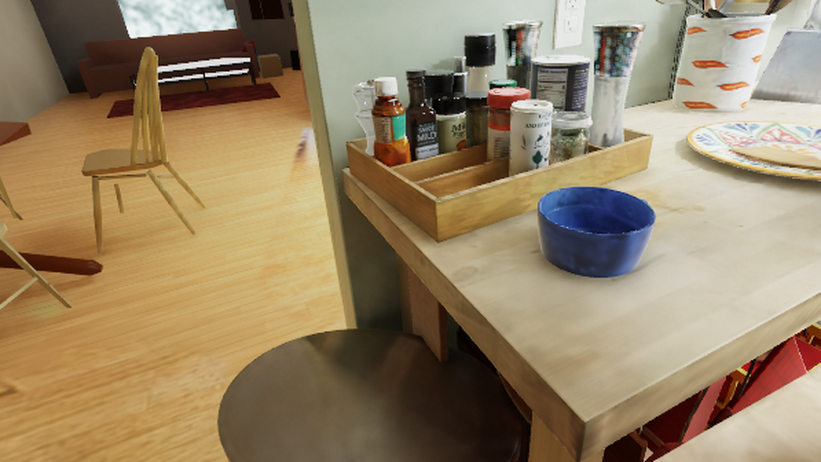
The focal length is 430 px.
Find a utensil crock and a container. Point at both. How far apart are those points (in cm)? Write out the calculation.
Utensil crock: at (710, 66), depth ≈ 83.3 cm
Container: at (532, 142), depth ≈ 51.9 cm
Gap in the image plane ≈ 46.7 cm
Depth gap = 83.3 − 51.9 = 31.4 cm
Distance = √(gap in the image plane² + depth gap²) = √(46.7² + 31.4²) = 56.3 cm
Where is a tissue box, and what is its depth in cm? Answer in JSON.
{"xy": [806, 74], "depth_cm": 87.5}
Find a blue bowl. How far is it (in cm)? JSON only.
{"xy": [609, 242], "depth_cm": 38.1}
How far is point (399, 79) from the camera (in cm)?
69.6
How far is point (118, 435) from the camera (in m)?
1.341
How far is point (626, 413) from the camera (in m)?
0.294
